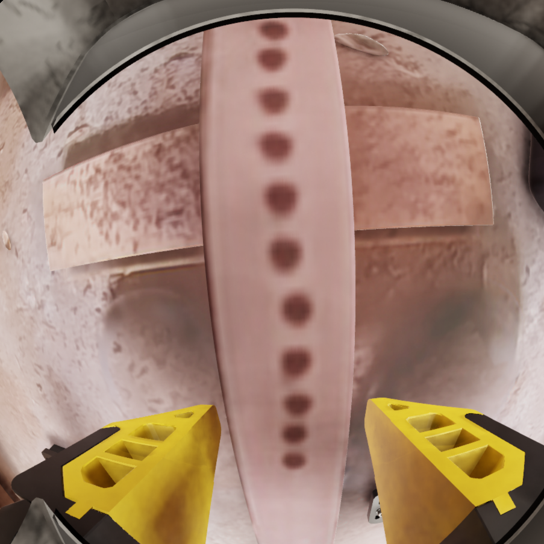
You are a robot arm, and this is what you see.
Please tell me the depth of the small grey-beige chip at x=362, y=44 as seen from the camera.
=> 160mm
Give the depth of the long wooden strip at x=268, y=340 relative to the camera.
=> 56mm
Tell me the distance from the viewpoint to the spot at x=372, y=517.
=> 205mm
